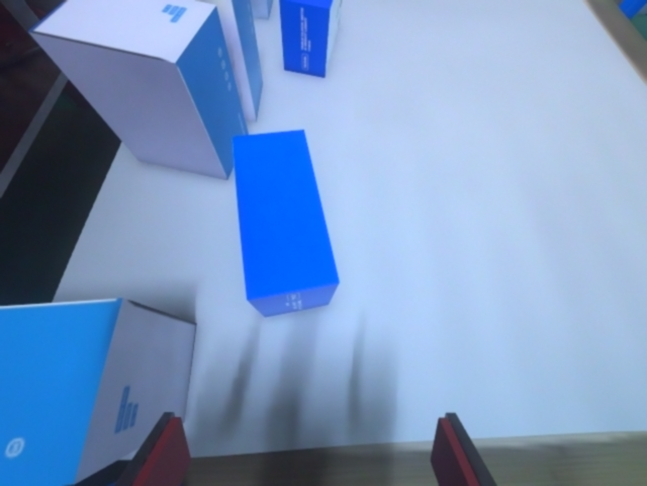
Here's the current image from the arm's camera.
Which is nearer to the camera, would you say: point (590, 220) or point (391, 338)?
Answer: point (391, 338)
Depth to point (553, 472), please. [inches]
Answer: 10
From the camera's point of view, how much farther is point (557, 30) than point (283, 79)? [inches]
Answer: 5
Estimate depth: point (403, 226). [inches]
Answer: 13
From where this photo was taken, how far away is point (347, 183)? [inches]
Answer: 14
Can you estimate how far point (553, 472) is from point (391, 338)? [inches]
Answer: 7
